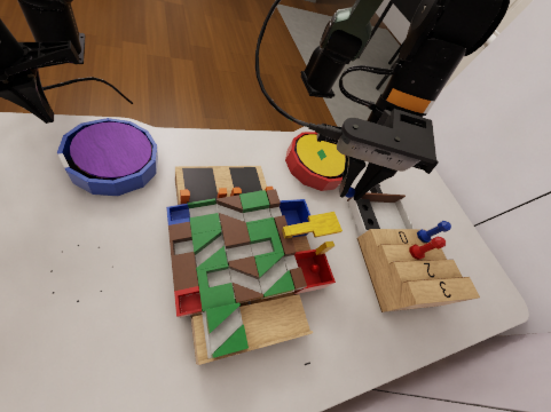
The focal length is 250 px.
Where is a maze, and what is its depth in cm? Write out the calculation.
Location: (201, 182)
Opposite edges: (249, 166), (266, 346)
Apparent span = √((266 - 249)² + (346 - 166)²) = 181 px
Actual span ≈ 31.9 cm
Distance from the camera = focal length × actual span / apparent span = 250 × 31.9 / 181 = 44.1 cm
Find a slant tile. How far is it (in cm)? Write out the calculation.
Location: (230, 323)
Opposite edges: (205, 334), (243, 326)
Apparent span = √((243 - 205)² + (334 - 326)²) = 39 px
Actual span ≈ 5.3 cm
Distance from the camera = focal length × actual span / apparent span = 250 × 5.3 / 39 = 34.0 cm
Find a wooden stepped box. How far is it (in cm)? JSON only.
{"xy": [411, 280], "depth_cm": 42.8}
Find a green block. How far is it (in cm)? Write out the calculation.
Location: (256, 206)
Opposite edges: (253, 192), (259, 221)
Apparent span = √((259 - 253)² + (221 - 192)²) = 30 px
Actual span ≈ 5.1 cm
Distance from the camera = focal length × actual span / apparent span = 250 × 5.1 / 30 = 42.5 cm
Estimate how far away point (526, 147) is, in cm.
57.4
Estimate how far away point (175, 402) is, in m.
0.33
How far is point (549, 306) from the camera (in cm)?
55.9
